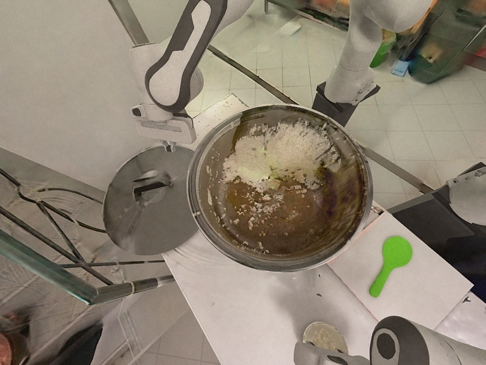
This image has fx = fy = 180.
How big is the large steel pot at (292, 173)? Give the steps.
True span ≈ 48.0 cm
Opposite edges: (186, 187), (373, 187)
Apparent span = 373 − 186 = 187 px
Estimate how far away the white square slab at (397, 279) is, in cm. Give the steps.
True span ≈ 27.1 cm
Opposite edges: (370, 310), (428, 246)
Apparent span = √((428 − 370)² + (310 − 246)²) = 86 px
Depth = focal length × true span ÷ apparent span = 180 × 27.1 ÷ 86 = 56.7 cm
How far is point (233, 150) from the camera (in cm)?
70.1
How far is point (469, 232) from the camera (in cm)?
57.9
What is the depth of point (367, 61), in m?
0.642
